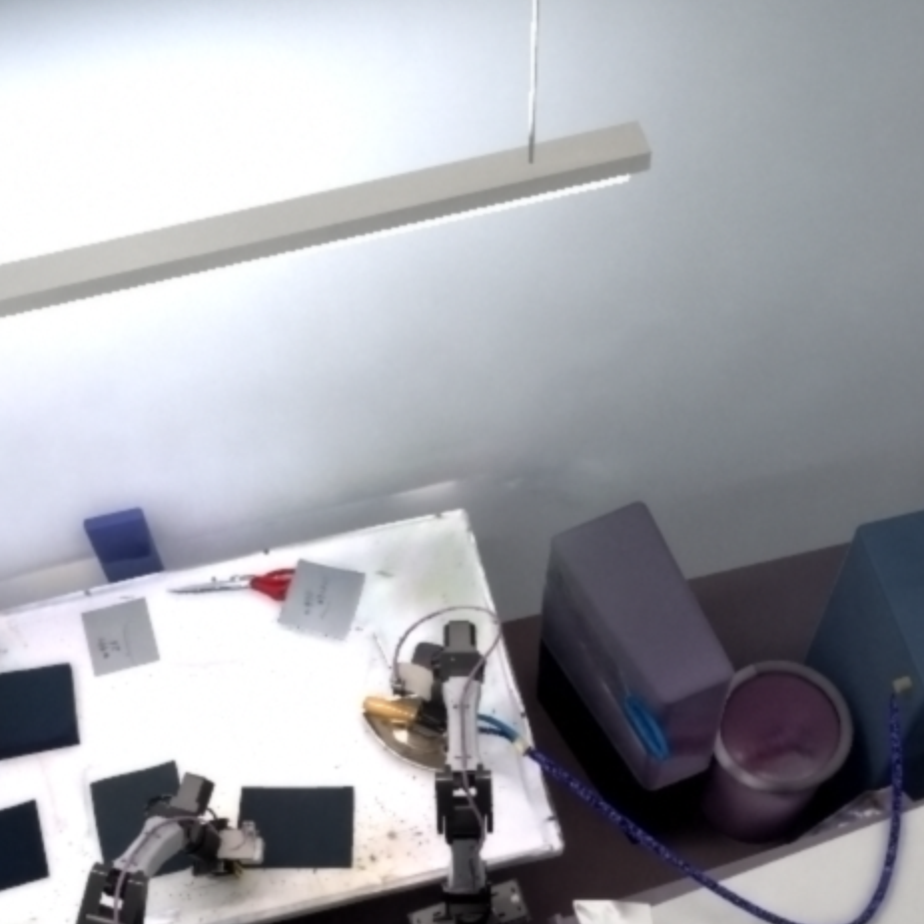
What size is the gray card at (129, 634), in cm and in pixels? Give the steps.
Physical span ≈ 13.2 cm
Edges: (88, 645), (153, 628)
Span in the image = √((153 - 88)² + (645 - 628)²) = 67 px
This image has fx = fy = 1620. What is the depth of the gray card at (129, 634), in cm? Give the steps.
Depth = focal length · physical span / span in the image = 1620 · 13.2 / 67 = 319.2 cm
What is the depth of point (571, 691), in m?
3.649
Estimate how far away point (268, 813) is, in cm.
303.8
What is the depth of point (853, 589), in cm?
337.7
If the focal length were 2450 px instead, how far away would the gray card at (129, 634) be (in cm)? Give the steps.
Depth = focal length · physical span / span in the image = 2450 · 13.2 / 67 = 482.7 cm
